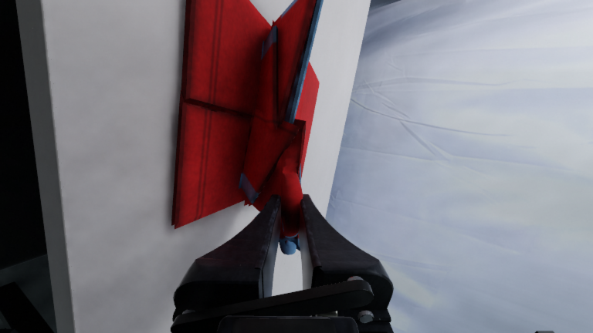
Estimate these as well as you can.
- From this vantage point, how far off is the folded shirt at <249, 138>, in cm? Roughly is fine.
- approx. 16 cm
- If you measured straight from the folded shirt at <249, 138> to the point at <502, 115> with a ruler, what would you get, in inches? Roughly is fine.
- approx. 35 in
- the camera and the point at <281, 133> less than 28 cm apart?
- yes
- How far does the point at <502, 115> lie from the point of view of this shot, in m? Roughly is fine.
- approx. 0.61 m
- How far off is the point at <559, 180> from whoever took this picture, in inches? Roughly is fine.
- approx. 23 in
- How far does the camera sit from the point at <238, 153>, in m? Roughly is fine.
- approx. 0.16 m
